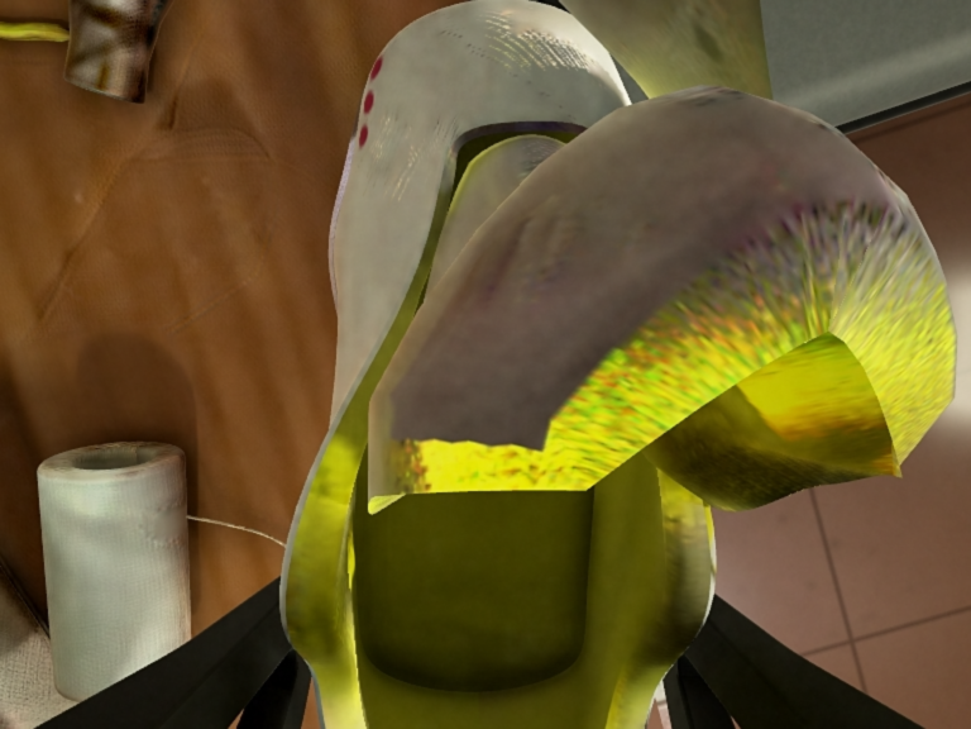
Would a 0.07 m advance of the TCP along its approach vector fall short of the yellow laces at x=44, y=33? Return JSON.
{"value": true}
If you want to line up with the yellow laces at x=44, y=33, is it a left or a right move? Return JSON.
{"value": "left"}
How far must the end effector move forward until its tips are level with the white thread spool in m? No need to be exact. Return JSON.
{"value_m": 0.07}
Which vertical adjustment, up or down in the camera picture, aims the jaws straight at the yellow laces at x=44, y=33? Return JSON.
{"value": "up"}
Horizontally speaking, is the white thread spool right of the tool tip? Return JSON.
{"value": false}
